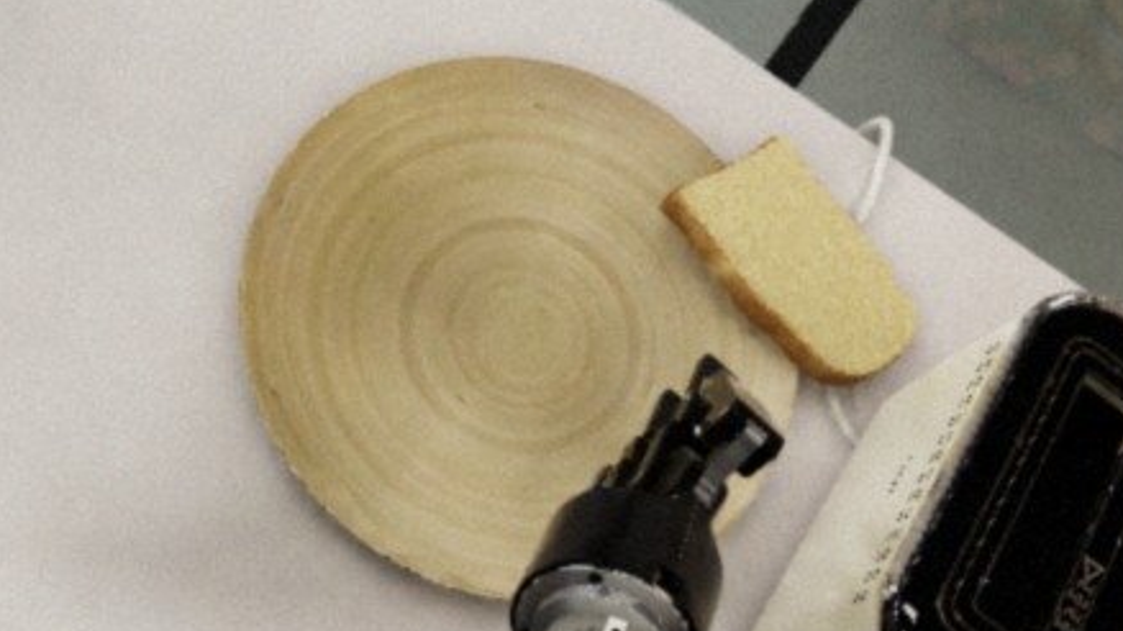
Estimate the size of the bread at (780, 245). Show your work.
Physical size ≈ 14.5 cm
Endpoints: (719, 169), (881, 371)
Size in the image = √((881 - 719)² + (371 - 169)²) = 259 px
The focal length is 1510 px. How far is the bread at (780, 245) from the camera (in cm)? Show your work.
Depth = focal length × physical size / size in the image = 1510 × 14.5 / 259 = 84.5 cm
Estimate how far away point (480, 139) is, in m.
0.83
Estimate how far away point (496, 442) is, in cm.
78.2
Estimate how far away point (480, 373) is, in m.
0.80
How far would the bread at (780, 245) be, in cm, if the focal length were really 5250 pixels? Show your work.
Depth = focal length × physical size / size in the image = 5250 × 14.5 / 259 = 293.9 cm
